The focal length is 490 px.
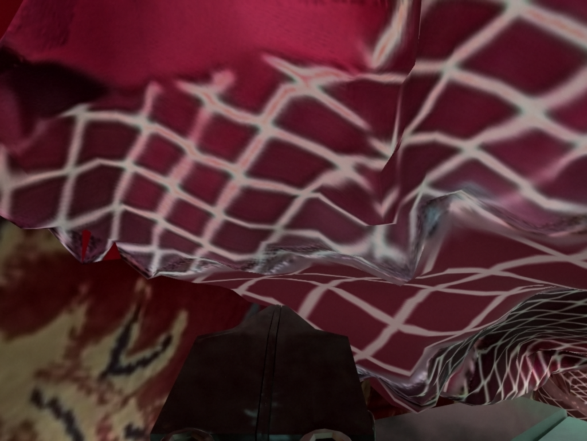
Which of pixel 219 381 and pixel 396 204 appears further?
pixel 396 204

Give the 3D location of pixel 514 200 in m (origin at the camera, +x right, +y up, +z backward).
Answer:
(0.043, 0.004, -0.096)

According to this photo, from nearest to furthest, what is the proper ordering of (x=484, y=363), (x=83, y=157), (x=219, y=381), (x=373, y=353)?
(x=219, y=381), (x=83, y=157), (x=373, y=353), (x=484, y=363)

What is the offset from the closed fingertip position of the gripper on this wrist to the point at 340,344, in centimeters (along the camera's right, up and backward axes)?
(1.0, 0.3, 4.1)

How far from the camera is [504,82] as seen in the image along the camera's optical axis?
0.273 ft

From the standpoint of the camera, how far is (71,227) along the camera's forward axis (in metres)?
0.121

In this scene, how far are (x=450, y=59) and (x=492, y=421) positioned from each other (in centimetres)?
22.5

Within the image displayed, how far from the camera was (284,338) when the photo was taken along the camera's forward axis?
0.076 m

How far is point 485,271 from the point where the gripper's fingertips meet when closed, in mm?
54

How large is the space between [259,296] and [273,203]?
0.261 ft

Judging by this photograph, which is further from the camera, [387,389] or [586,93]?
[387,389]

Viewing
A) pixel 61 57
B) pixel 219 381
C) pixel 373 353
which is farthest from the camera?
pixel 373 353

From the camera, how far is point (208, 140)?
10.3 centimetres

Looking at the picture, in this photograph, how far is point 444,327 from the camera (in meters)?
0.156

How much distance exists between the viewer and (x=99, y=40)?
0.310 feet

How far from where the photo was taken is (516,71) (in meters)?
0.081

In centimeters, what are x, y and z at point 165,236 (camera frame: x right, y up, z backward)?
(-3.5, -0.4, -13.4)

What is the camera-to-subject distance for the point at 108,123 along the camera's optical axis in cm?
11.0

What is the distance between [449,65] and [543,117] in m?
0.018

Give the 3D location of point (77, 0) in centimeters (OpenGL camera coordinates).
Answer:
(-4.0, 4.0, -9.0)

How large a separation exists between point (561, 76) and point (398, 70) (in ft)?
0.091

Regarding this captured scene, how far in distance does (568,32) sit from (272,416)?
2.71 inches

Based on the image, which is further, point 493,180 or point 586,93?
point 493,180

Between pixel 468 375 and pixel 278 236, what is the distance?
151mm

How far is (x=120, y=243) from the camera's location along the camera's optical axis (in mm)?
136

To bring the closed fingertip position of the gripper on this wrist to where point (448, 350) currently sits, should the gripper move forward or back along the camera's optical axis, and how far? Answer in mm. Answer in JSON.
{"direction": "forward", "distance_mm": 68}

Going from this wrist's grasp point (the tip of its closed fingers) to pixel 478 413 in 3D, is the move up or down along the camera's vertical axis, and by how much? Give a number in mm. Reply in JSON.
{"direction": "down", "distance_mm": 82}
